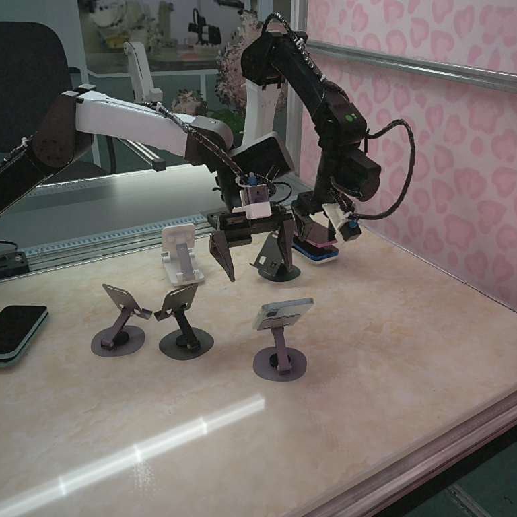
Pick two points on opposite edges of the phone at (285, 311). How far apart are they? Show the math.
Actual size ≈ 7.7 cm
Opposite edges: (255, 317), (309, 308)
Apparent size = √((309 − 255)² + (317 − 308)²) = 55 px
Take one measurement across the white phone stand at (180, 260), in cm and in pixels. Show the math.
Actual size ≈ 11.8 cm
Opposite edges: (175, 225), (185, 284)
Apparent size = √((185 − 175)² + (284 − 225)²) = 60 px
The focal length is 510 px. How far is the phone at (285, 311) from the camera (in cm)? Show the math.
Depth = focal length × actual size / apparent size = 510 × 7.7 / 55 = 71.4 cm
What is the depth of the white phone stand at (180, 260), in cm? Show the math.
Depth = focal length × actual size / apparent size = 510 × 11.8 / 60 = 100.3 cm
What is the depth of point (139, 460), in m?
0.623
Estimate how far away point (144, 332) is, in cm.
85.1
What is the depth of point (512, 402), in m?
0.771
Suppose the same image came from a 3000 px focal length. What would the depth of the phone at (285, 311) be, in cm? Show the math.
Depth = focal length × actual size / apparent size = 3000 × 7.7 / 55 = 420.0 cm
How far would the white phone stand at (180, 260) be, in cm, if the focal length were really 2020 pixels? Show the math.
Depth = focal length × actual size / apparent size = 2020 × 11.8 / 60 = 397.3 cm
